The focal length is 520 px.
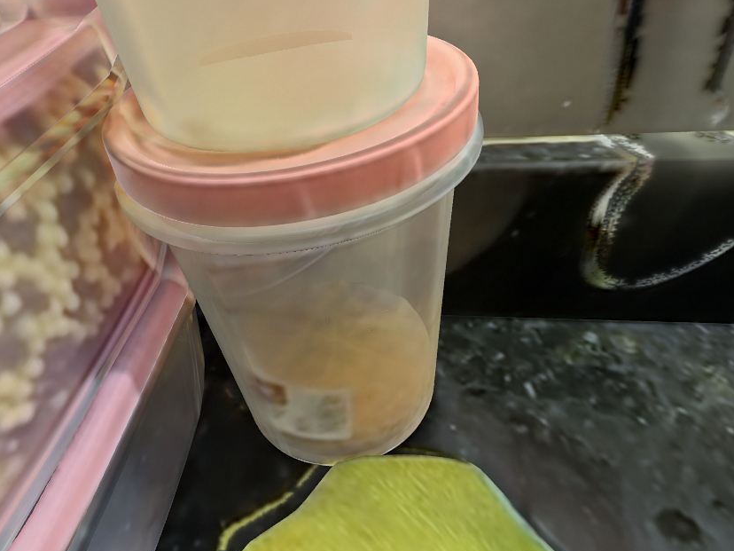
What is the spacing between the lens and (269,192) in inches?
4.85

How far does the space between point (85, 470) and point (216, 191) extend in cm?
8.7

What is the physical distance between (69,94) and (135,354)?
0.083 m

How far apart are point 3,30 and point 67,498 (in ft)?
0.520

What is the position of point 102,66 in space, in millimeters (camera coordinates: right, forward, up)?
(-73, 139, 58)

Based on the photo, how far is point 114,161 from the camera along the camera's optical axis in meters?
0.139

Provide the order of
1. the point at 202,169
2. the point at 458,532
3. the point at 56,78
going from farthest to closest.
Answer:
the point at 458,532
the point at 202,169
the point at 56,78

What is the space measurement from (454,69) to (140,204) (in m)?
0.104

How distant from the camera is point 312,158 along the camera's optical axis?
0.139 m

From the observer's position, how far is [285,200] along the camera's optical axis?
0.125 m

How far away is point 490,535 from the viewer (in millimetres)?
200

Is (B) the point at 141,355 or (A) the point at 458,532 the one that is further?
(A) the point at 458,532

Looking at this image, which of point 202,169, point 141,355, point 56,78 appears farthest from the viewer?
point 141,355

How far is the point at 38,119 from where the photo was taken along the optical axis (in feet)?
0.375

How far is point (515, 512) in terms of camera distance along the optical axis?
212 mm

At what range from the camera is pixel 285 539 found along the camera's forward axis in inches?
7.74

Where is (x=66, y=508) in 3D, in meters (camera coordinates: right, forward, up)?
(-0.079, 0.133, -0.061)

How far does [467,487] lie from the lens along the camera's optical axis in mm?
217

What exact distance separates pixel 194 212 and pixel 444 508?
149 millimetres

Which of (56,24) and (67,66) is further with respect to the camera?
(56,24)

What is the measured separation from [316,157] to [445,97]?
0.161 feet

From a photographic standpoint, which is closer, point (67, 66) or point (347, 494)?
point (67, 66)

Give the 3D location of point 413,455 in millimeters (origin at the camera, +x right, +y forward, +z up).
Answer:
(20, 228, -77)
